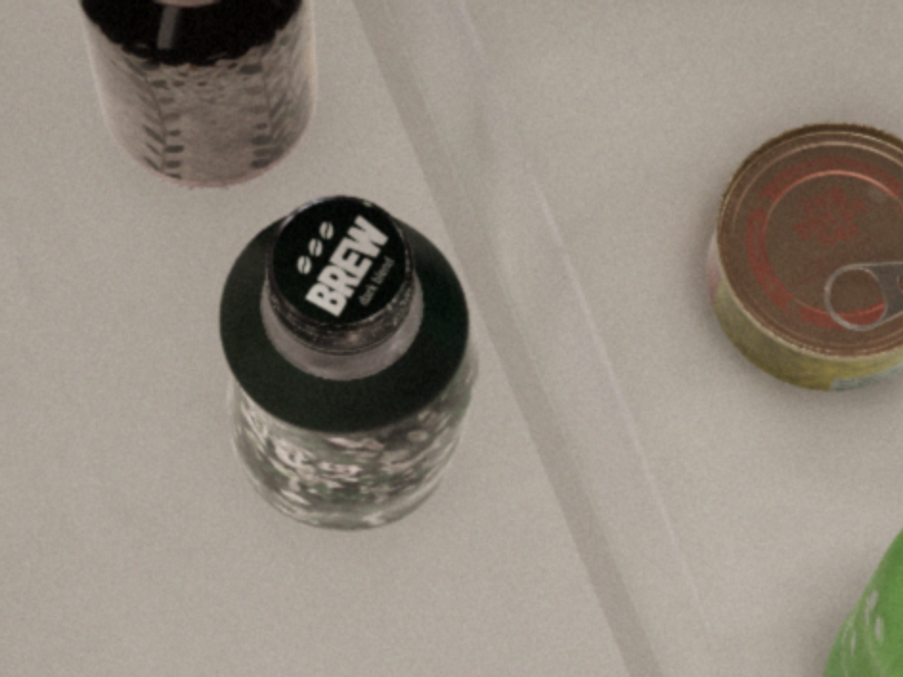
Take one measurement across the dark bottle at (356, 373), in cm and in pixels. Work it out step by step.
True size ≈ 6.7 cm
Edges: (231, 373), (477, 373)
Size in the image = 477 − 231 = 246 px
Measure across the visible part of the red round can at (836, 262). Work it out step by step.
True size ≈ 8.1 cm
Edges: (805, 387), (870, 126)
Size in the image = √((870 − 805)² + (387 − 126)²) = 269 px
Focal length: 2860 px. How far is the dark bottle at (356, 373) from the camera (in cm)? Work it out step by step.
Distance from the camera = focal length × true size ÷ size in the image = 2860 × 6.7 ÷ 246 = 77.9 cm
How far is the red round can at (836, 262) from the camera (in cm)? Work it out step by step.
Distance from the camera = focal length × true size ÷ size in the image = 2860 × 8.1 ÷ 269 = 86.1 cm
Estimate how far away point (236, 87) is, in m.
0.790
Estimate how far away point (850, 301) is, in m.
0.837
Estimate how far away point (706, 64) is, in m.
0.889
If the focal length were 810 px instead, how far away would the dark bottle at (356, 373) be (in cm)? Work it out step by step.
Distance from the camera = focal length × true size ÷ size in the image = 810 × 6.7 ÷ 246 = 22.1 cm
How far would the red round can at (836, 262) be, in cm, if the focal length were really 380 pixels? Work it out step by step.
Distance from the camera = focal length × true size ÷ size in the image = 380 × 8.1 ÷ 269 = 11.4 cm
